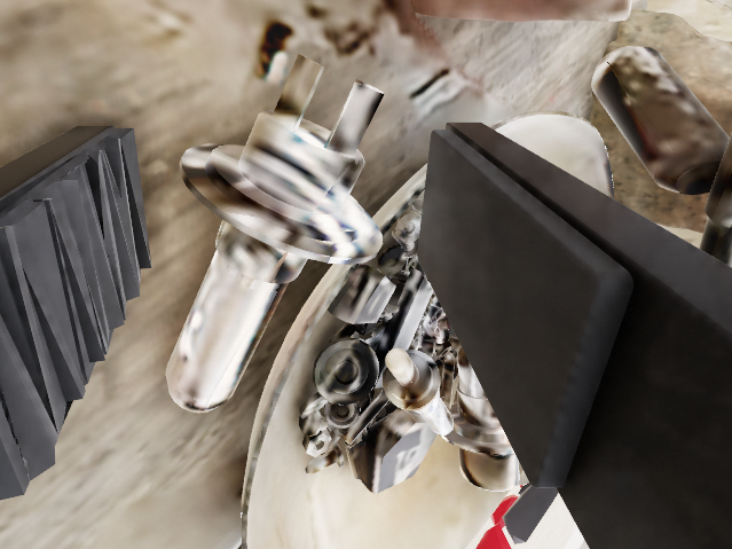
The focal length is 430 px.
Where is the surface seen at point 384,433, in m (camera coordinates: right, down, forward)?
(0.002, 0.049, 0.166)

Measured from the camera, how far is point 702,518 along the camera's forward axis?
0.038 m

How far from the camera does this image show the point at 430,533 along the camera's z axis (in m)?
0.224

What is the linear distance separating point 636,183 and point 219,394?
0.746 feet

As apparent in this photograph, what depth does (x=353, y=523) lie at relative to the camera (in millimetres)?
190

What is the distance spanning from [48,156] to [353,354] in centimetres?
9.8

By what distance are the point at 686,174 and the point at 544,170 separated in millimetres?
128

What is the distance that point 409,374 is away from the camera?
13.6 cm

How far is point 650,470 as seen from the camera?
0.137 feet

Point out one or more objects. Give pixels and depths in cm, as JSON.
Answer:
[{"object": "angular metal fastener", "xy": [386, 447], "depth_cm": 16.3}, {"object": "round dark grey fastener", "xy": [352, 379], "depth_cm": 13.6}, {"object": "headlight bulb", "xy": [267, 226], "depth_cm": 6.5}]

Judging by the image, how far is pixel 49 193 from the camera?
4.5 centimetres

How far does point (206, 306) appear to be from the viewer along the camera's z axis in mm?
85

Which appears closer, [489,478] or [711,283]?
[711,283]

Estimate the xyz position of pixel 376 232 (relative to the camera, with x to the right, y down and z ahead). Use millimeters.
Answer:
(0, -11, 87)

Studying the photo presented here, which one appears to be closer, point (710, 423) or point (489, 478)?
point (710, 423)

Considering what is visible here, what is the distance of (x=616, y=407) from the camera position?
0.044 meters
